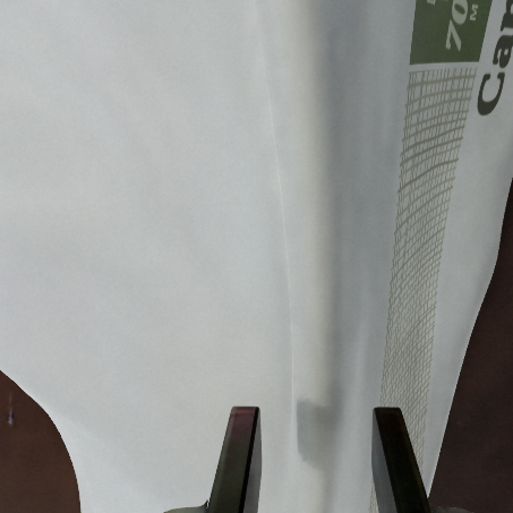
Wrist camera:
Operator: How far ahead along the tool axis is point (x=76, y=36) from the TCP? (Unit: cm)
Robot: 9.0 centimeters forward.
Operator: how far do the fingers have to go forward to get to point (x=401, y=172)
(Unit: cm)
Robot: 6.2 centimeters along the approach axis.
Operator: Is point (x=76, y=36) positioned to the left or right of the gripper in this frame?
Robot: I'd say left.
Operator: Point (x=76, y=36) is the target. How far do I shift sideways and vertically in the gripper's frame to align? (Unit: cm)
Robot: The gripper should go 8.8 centimeters left and 10.0 centimeters up.
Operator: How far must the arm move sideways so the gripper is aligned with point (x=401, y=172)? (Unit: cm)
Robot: Just about 3.1 centimeters right.
